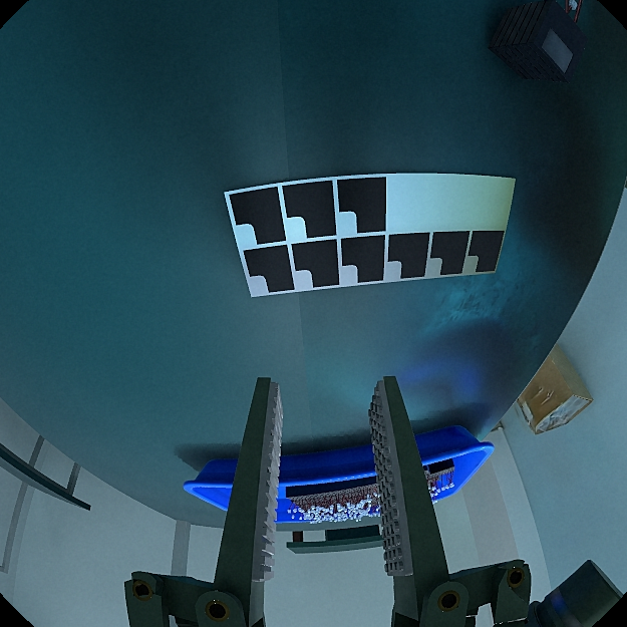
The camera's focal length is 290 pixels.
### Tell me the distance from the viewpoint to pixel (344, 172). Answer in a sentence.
In camera coordinates, pixel (344, 172) has a depth of 5 inches.

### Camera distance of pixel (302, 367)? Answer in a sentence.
The camera sees pixel (302, 367) at a depth of 8 inches.

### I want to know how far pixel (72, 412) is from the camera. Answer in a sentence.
By my estimate, pixel (72, 412) is 10 inches from the camera.

